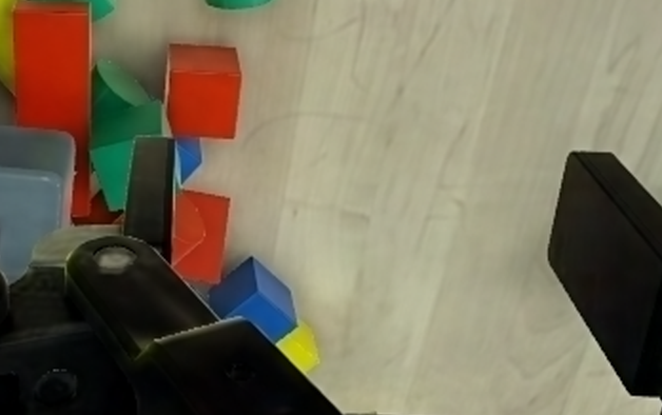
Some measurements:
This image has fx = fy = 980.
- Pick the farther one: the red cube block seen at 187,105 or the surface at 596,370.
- Checking the red cube block seen at 187,105 against the surface at 596,370, the farther from the camera turns out to be the surface at 596,370.
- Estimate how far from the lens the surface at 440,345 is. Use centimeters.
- Along the camera's viewing axis, the surface at 440,345 is 51.8 cm out.
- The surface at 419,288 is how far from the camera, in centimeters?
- In camera coordinates, the surface at 419,288 has a depth of 49.7 cm.
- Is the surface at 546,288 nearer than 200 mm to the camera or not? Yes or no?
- no
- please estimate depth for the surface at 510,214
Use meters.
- From the viewpoint of this photo, the surface at 510,214 is 0.482 m away.
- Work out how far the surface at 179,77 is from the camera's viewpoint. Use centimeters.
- The camera sees the surface at 179,77 at a depth of 38.5 cm.
